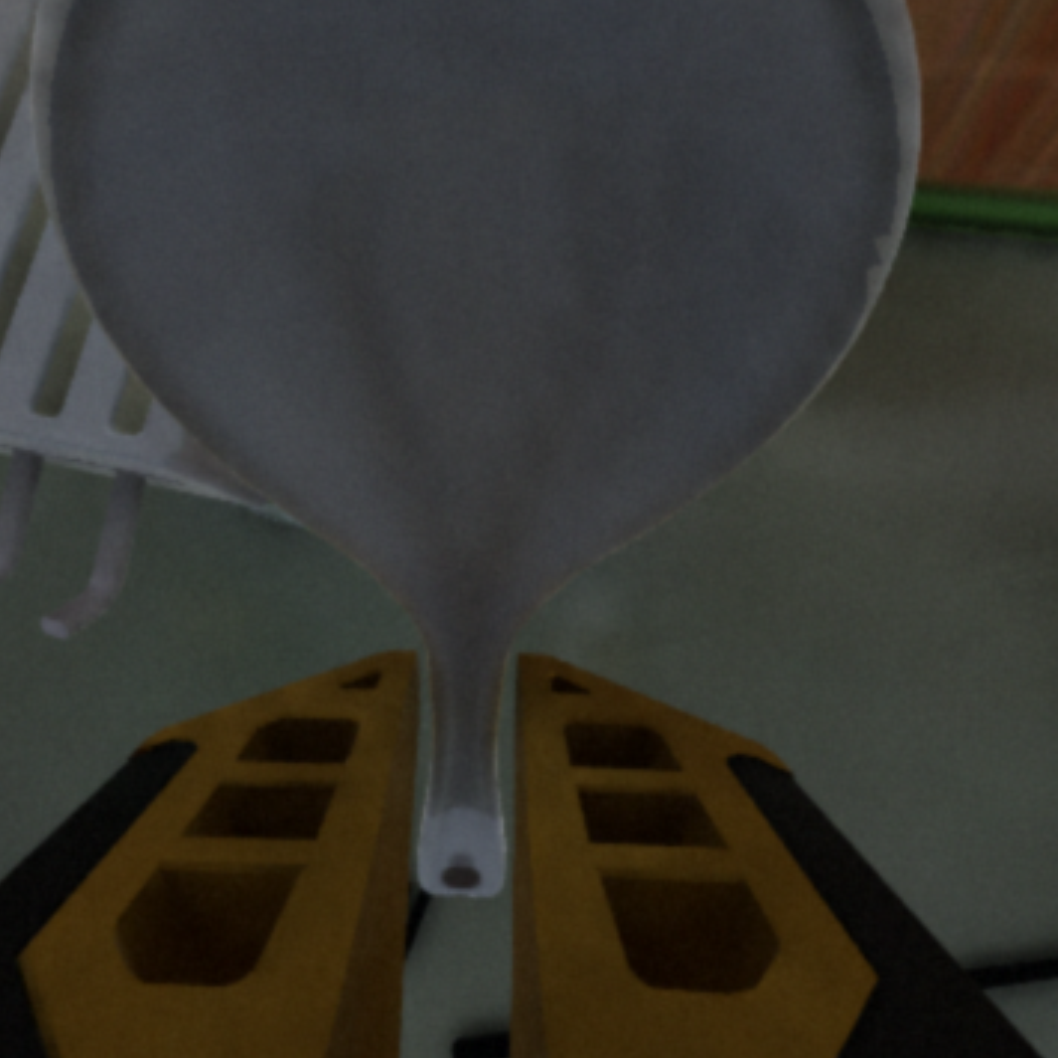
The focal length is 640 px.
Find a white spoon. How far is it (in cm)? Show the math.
Location: (382, 111)
Opposite edges: (179, 423), (905, 5)
Apparent size = √((905 - 179)² + (423 - 5)²) = 838 px
Actual size ≈ 4.0 cm
Depth = focal length × actual size / apparent size = 640 × 4.0 / 838 = 3.1 cm
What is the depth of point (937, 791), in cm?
22.1
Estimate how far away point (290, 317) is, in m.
0.043
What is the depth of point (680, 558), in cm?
25.4
